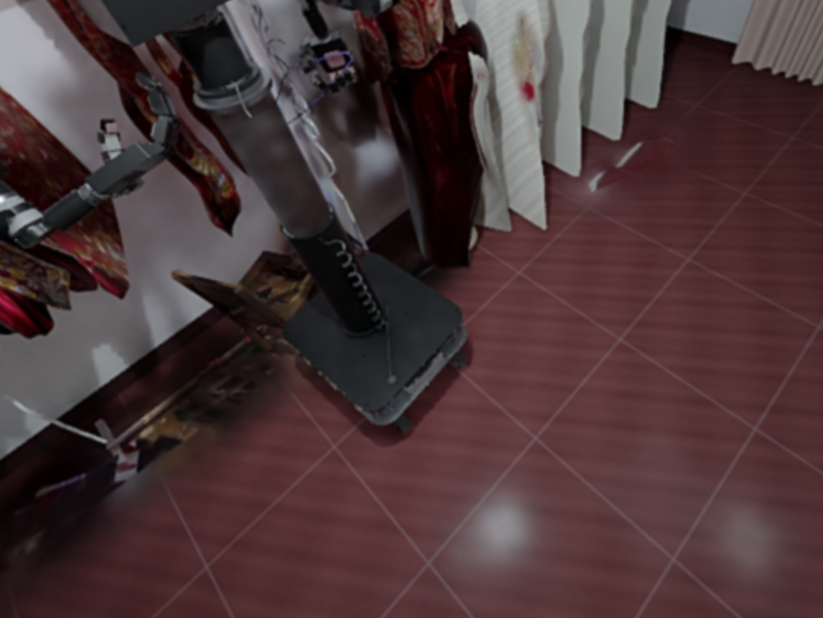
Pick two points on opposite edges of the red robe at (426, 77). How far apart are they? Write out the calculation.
Physical span: about 46.4 cm
Endpoints: (380, 93), (488, 58)
Span in pixels = sqrt((488 - 380)^2 + (93 - 58)^2) = 114 px
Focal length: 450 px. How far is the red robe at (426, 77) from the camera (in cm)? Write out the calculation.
Depth = focal length * physical span / span in pixels = 450 * 46.4 / 114 = 183.2 cm
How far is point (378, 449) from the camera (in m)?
1.877
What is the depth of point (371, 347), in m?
1.720
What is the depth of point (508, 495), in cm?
171.2
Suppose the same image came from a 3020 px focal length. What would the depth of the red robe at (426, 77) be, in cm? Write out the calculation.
Depth = focal length * physical span / span in pixels = 3020 * 46.4 / 114 = 1229.2 cm
